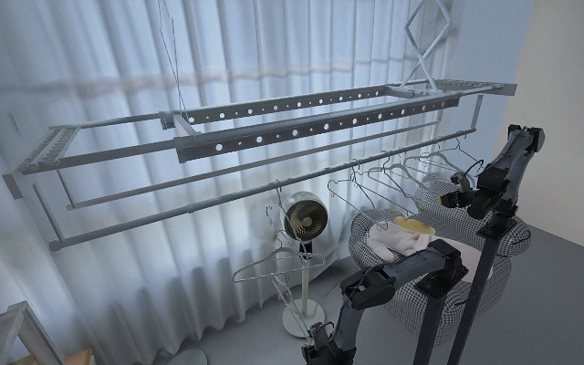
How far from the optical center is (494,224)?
1158mm

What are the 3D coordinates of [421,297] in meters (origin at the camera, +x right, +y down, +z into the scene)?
(0.758, 0.673, 1.622)

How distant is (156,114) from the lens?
982 mm

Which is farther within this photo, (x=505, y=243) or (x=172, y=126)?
(x=505, y=243)

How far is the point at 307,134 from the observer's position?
2.886 ft

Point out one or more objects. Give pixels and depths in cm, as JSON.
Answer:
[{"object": "white plastic hanger", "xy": [393, 166], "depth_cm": 131.4}]

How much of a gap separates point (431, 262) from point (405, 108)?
0.572 m

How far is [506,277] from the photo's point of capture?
1.892 m

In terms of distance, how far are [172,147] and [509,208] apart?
1228 millimetres

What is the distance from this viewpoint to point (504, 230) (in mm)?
1141

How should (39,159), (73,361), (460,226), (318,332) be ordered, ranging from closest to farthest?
(39,159), (318,332), (73,361), (460,226)

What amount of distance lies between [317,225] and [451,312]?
89.5 centimetres

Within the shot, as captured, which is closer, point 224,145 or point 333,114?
point 224,145

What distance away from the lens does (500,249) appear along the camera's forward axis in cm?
182.4

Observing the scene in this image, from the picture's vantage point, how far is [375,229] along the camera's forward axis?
1.917 m

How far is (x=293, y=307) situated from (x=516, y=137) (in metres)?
1.771

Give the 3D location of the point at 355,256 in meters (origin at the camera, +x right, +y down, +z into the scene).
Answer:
(0.466, 0.546, 2.029)

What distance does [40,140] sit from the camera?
0.730 m
